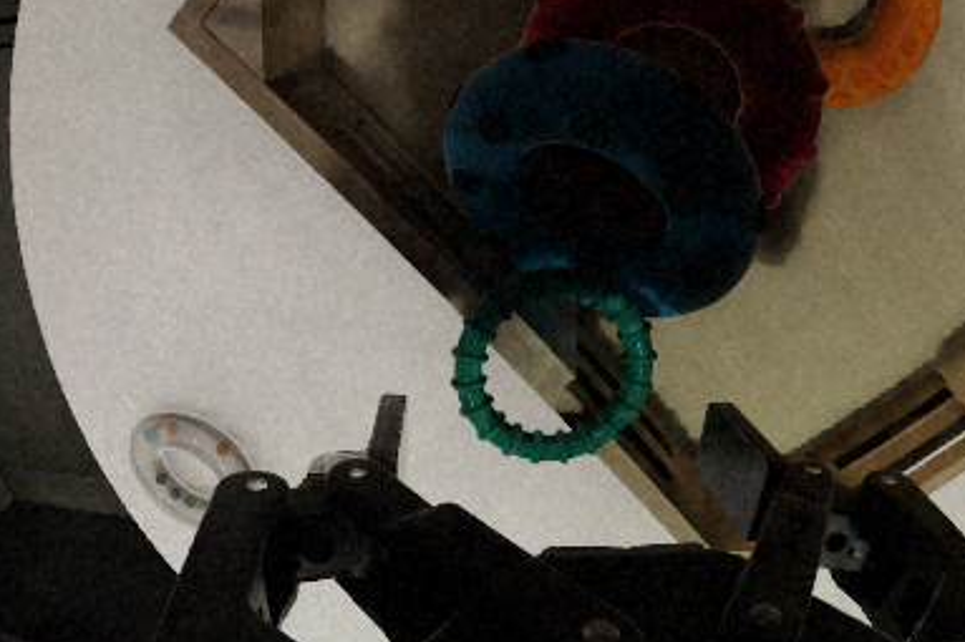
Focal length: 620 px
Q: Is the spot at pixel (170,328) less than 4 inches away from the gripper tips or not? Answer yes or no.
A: No.
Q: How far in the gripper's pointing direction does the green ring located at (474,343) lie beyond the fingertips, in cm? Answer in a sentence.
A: To be level with the green ring located at (474,343), the gripper must still advance 1.0 centimetres.
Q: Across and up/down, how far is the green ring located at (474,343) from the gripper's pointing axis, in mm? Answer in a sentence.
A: To center the green ring located at (474,343) on the tool axis, the gripper moves 23 millimetres to the left and 13 millimetres up.
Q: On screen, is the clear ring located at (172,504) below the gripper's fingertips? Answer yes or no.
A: Yes.
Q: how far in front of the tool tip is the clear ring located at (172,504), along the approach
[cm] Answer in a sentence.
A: The forward offset of the clear ring located at (172,504) from the gripper's fingertips along the gripper's pointing direction is 11.5 centimetres.
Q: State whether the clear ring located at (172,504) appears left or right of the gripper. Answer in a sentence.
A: The side of the gripper that the clear ring located at (172,504) is on is the left.
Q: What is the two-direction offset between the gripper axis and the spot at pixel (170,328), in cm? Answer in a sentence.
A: The in-plane displacement from the gripper axis to the spot at pixel (170,328) amounts to 16.6 centimetres to the left and 2.0 centimetres down.
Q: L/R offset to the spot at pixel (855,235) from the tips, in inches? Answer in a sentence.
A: The lateral shift required before the jaws line up with the spot at pixel (855,235) is 4.8 inches to the right.
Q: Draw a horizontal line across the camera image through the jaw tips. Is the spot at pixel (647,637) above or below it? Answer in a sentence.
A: The spot at pixel (647,637) appears below the jaw tips in the camera image.
